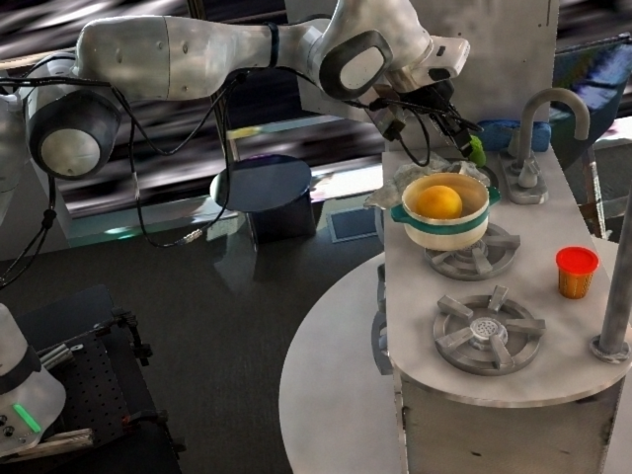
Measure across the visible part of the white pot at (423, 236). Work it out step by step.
Real size ≈ 13.0 cm
Edges: (403, 191), (485, 229)
Apparent size = √((485 - 403)² + (229 - 191)²) = 90 px
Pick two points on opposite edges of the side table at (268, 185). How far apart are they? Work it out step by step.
Real size ≈ 40.1 cm
Edges: (266, 155), (272, 241)
Apparent size = √((272 - 266)² + (241 - 155)²) = 86 px
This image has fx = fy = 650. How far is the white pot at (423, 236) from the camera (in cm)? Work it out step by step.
Distance from the camera = focal length × real size / apparent size = 650 × 13.0 / 90 = 93.9 cm
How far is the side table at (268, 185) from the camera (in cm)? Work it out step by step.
Distance from the camera = focal length × real size / apparent size = 650 × 40.1 / 86 = 303.1 cm
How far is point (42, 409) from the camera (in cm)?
112.1
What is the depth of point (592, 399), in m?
0.863
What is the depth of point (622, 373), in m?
0.755
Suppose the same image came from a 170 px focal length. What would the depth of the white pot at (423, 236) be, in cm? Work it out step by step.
Distance from the camera = focal length × real size / apparent size = 170 × 13.0 / 90 = 24.6 cm
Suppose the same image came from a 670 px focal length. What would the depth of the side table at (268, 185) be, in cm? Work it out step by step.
Distance from the camera = focal length × real size / apparent size = 670 × 40.1 / 86 = 312.4 cm
